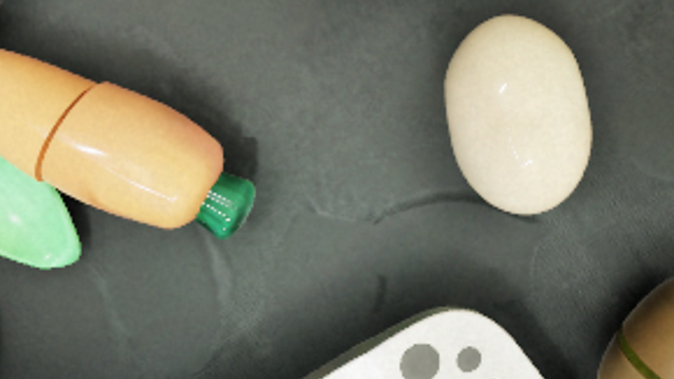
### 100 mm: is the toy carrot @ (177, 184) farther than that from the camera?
yes

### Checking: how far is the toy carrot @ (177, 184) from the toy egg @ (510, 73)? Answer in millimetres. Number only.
102

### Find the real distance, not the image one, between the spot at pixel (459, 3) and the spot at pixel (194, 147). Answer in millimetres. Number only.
95

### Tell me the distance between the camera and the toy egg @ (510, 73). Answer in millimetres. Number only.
206

